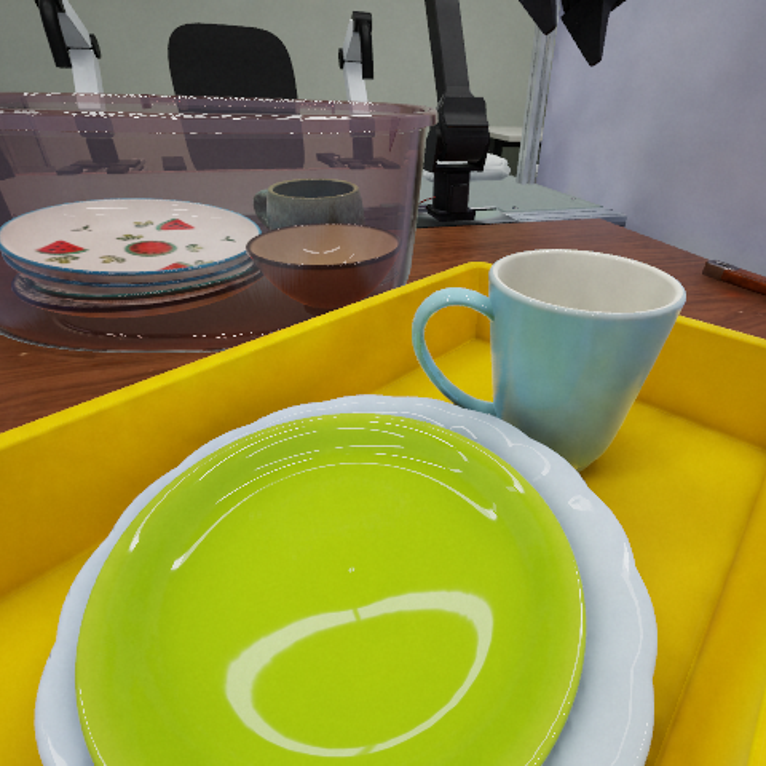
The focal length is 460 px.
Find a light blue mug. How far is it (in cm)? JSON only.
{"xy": [576, 319], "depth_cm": 17.8}
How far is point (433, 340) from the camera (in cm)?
33.5
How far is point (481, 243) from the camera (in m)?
0.628
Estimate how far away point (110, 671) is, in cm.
12.2
